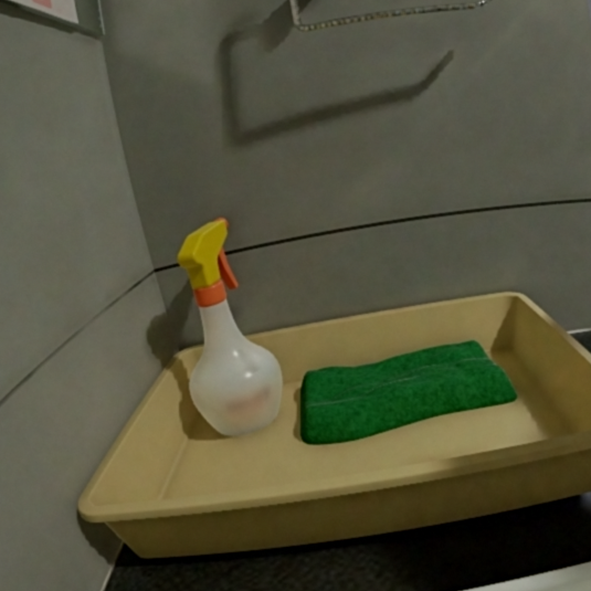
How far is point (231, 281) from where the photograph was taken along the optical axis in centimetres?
50.8

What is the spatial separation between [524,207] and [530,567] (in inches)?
15.28

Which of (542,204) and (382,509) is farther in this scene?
(542,204)

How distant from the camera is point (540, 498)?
284 mm

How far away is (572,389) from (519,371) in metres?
0.109

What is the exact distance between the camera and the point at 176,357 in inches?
21.78

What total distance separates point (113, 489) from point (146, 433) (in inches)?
3.30

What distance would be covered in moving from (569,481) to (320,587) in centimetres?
18.2

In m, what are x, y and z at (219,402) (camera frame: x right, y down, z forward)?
(-0.073, 0.099, 0.452)

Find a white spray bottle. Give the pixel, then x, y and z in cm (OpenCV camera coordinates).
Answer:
(244, 373), at (-4.8, 7.3, 45.7)

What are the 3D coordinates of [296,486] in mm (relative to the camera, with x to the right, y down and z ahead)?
(-1, 114, 279)

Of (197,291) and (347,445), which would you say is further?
(197,291)

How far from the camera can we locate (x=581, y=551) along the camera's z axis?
238 mm

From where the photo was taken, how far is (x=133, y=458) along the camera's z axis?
38.9cm

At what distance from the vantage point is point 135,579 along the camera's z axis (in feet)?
1.018

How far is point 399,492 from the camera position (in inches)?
11.10

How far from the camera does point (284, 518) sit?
0.973ft

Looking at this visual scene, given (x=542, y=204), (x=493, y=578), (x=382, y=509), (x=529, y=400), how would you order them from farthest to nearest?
(x=542, y=204) → (x=529, y=400) → (x=382, y=509) → (x=493, y=578)
